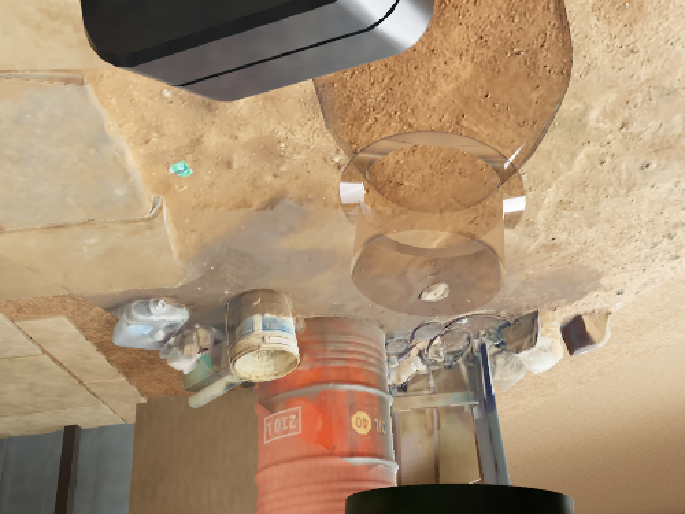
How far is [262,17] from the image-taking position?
85mm

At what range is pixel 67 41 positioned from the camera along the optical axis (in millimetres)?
1580

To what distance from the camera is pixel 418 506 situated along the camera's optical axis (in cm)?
7.7

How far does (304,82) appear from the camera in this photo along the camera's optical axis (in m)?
1.863

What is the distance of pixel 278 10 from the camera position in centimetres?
8.4

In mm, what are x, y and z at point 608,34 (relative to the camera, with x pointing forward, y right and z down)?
(1757, 688, -572)

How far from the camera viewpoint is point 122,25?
0.094 meters

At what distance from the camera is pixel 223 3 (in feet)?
0.285

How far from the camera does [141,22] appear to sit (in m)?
0.092

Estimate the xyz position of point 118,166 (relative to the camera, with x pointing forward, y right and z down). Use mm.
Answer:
(1950, -570, -236)

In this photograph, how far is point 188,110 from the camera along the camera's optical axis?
1887 mm
